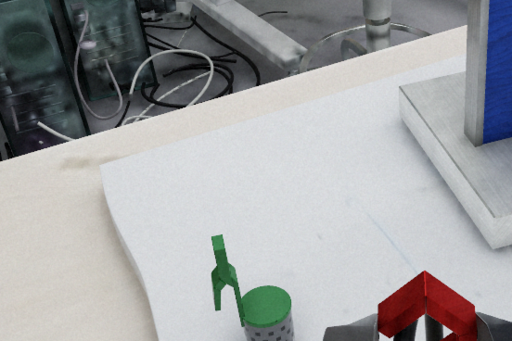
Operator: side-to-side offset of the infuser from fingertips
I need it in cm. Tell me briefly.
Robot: Best guess: 6.5 centimetres to the left.
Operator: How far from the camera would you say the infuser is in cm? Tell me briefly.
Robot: It's roughly 37.7 centimetres from the lens.
